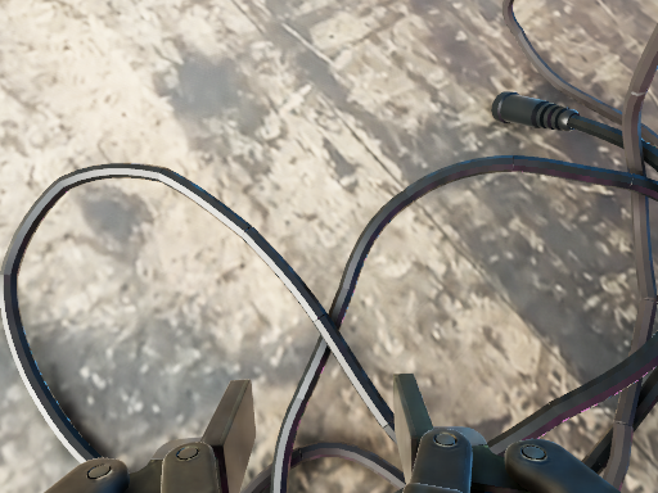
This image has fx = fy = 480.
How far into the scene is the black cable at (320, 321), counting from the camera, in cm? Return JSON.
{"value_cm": 21.8}
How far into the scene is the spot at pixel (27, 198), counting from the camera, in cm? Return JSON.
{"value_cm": 28.6}
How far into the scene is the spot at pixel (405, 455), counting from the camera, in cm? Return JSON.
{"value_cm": 13.2}
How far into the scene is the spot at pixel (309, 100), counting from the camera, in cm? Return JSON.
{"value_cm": 34.0}
